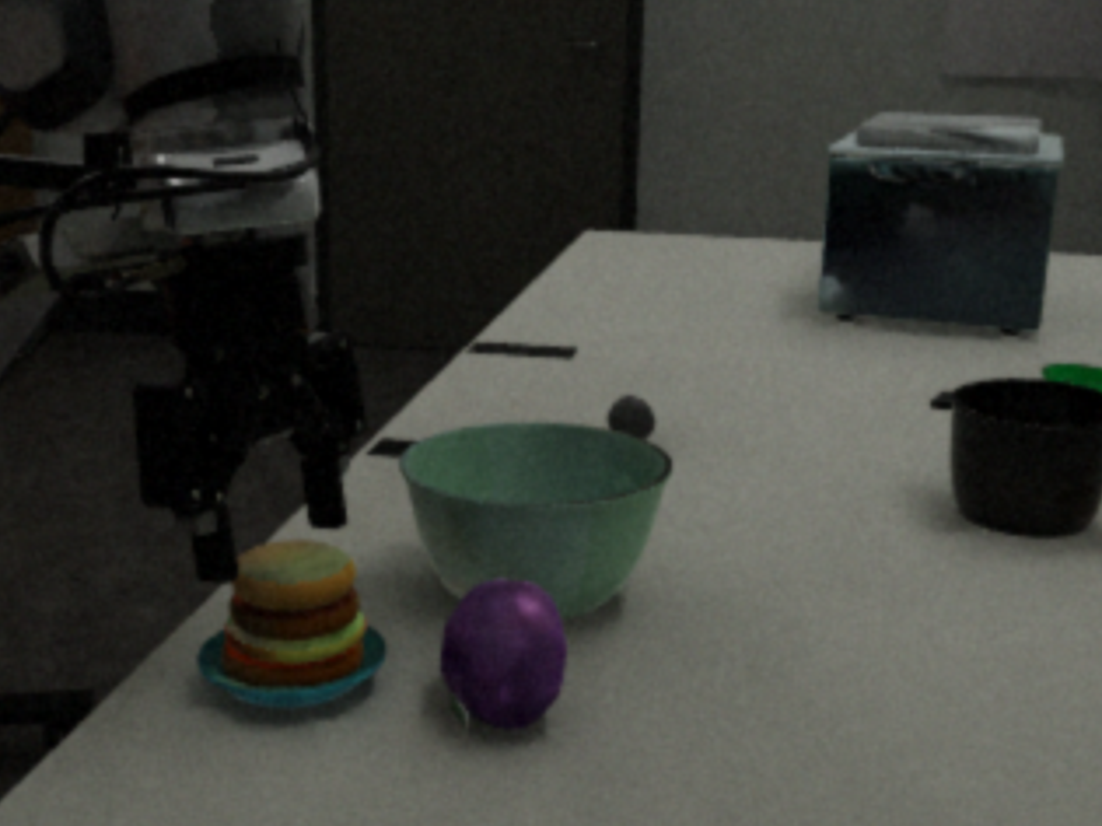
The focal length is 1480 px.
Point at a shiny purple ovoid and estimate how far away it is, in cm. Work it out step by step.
Location: (519, 649)
Edge pixels: (503, 577), (503, 728)
Apparent size = 728 − 577 = 151 px
True size ≈ 7.3 cm
Depth = focal length × true size / apparent size = 1480 × 7.3 / 151 = 71.5 cm
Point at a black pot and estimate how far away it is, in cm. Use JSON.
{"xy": [1005, 435], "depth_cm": 99.2}
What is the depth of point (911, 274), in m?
1.636
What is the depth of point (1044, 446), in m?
0.983
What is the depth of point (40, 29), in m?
0.705
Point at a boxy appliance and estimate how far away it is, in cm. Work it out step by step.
Location: (963, 239)
Edge pixels: (825, 210), (1052, 229)
Apparent size = √((1052 − 825)² + (229 − 210)²) = 228 px
True size ≈ 23.9 cm
Depth = focal length × true size / apparent size = 1480 × 23.9 / 228 = 155.1 cm
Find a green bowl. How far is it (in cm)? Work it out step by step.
Location: (540, 516)
Edge pixels: (410, 487), (649, 537)
Apparent size = √((649 − 410)² + (537 − 487)²) = 244 px
True size ≈ 14.2 cm
Depth = focal length × true size / apparent size = 1480 × 14.2 / 244 = 86.1 cm
